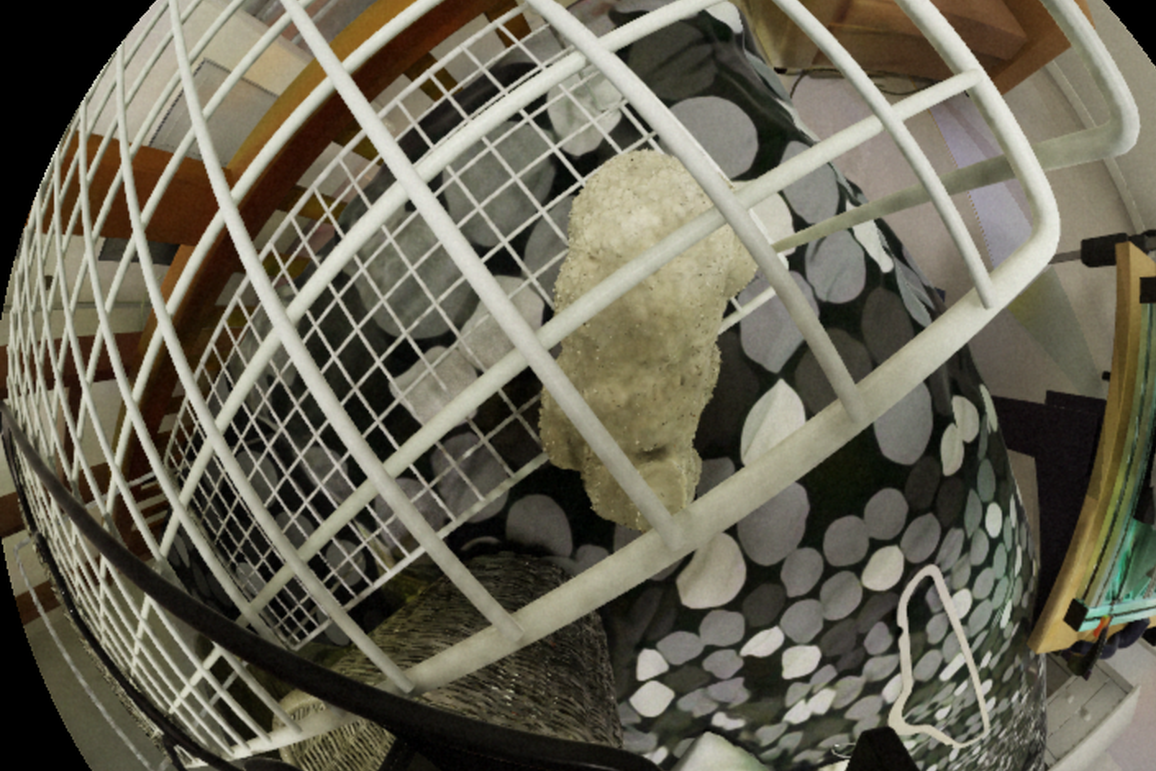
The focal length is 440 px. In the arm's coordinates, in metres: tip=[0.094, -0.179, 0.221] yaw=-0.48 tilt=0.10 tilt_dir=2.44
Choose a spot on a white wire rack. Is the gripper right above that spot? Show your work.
White wire rack: pixel (541, 212)
Spot straight below the gripper: (663, 523)
Gap right in the image ≈ -0.067 m
Gap up in the image ≈ 0.158 m
Image right, in the arm's axes = (cos(yaw), sin(yaw)) = (cos(-0.48), sin(-0.48)) = (0.887, -0.462)
Image up, in the arm's axes = (-sin(yaw), cos(yaw)) = (0.462, 0.887)
Move = gap right × image right + gap up × image up = -0.067 × (0.887, -0.462) + 0.158 × (0.462, 0.887) = (0.014, 0.171) m
Target = tip + move = (0.094, -0.179) + (0.014, 0.171) = (0.108, -0.008) m
Length of the move = √(0.014² + 0.171²) = 0.172 m
Lined up (within 0.02 m)? 0.172 ≥ 0.02, so no
